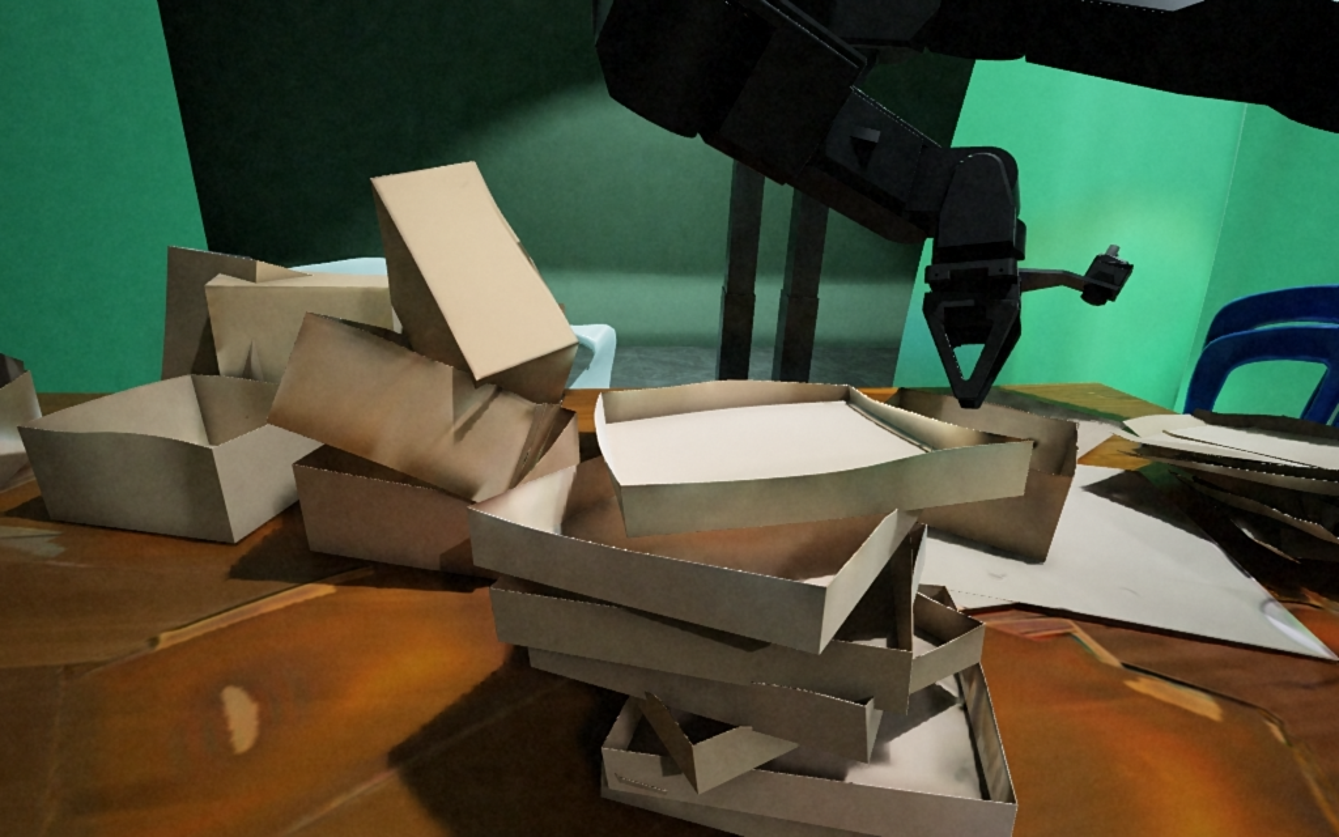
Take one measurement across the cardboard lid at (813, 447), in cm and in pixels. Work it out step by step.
Actual size ≈ 16.5 cm
Opposite edges: (605, 465), (987, 432)
Size in pixels = √((987 - 605)² + (465 - 432)²) = 383 px
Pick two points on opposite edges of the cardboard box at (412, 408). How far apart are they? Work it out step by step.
Actual size ≈ 16.4 cm
Opposite edges: (287, 362), (539, 455)
Size in pixels = √((539 - 287)² + (455 - 362)²) = 269 px
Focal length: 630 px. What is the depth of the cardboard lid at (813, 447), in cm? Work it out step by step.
Depth = focal length · actual size / size in pixels = 630 · 16.5 / 383 = 27.1 cm
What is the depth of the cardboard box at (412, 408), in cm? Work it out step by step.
Depth = focal length · actual size / size in pixels = 630 · 16.4 / 269 = 38.4 cm
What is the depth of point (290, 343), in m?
0.584
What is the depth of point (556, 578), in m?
0.231
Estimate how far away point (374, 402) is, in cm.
37.3
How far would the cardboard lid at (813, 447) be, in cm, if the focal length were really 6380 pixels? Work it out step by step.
Depth = focal length · actual size / size in pixels = 6380 · 16.5 / 383 = 274.9 cm
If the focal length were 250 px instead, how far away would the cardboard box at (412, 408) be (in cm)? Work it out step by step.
Depth = focal length · actual size / size in pixels = 250 · 16.4 / 269 = 15.2 cm
